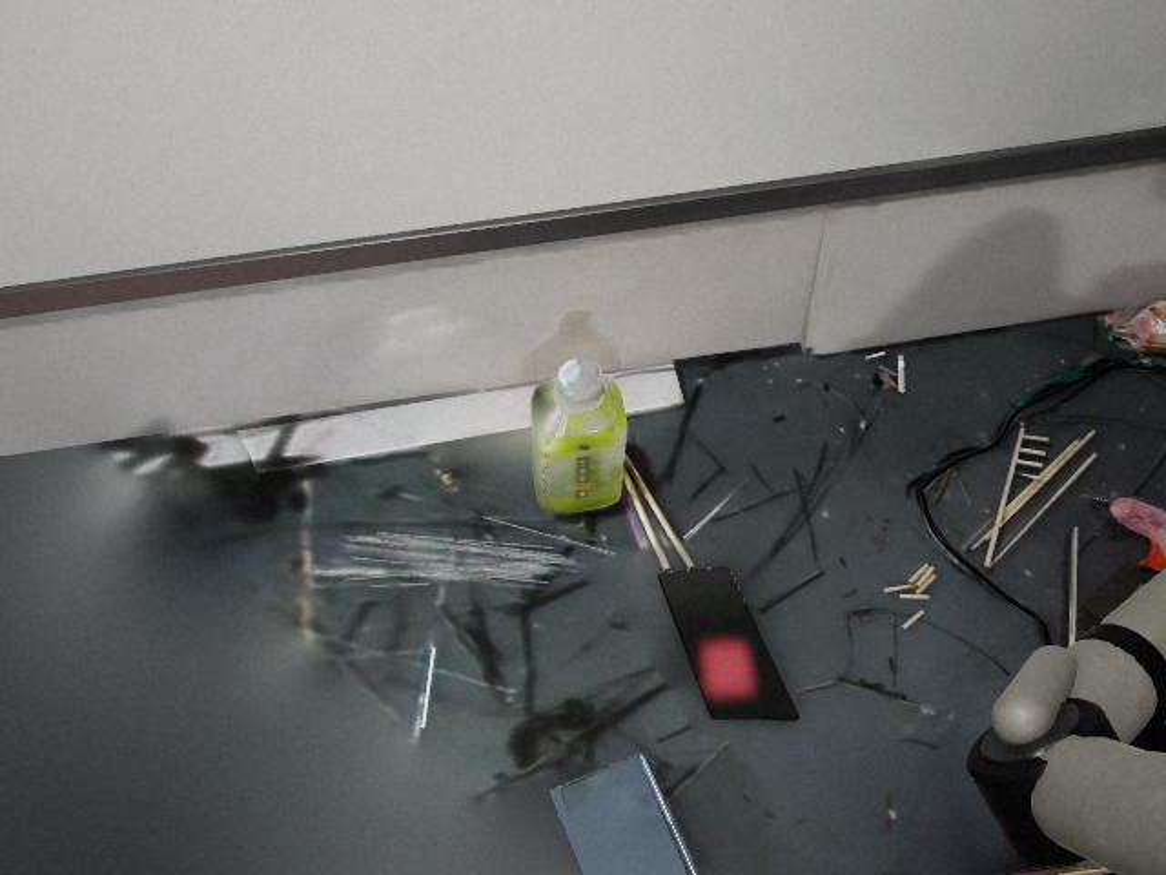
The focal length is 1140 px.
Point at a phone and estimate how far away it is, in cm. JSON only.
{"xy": [729, 664], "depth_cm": 111.6}
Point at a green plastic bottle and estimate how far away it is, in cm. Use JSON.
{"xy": [591, 442], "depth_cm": 110.3}
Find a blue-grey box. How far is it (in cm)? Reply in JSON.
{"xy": [622, 815], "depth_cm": 100.2}
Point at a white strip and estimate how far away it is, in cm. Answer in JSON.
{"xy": [301, 443], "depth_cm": 127.9}
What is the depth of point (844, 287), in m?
1.234
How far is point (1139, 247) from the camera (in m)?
1.251
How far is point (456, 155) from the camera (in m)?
1.012
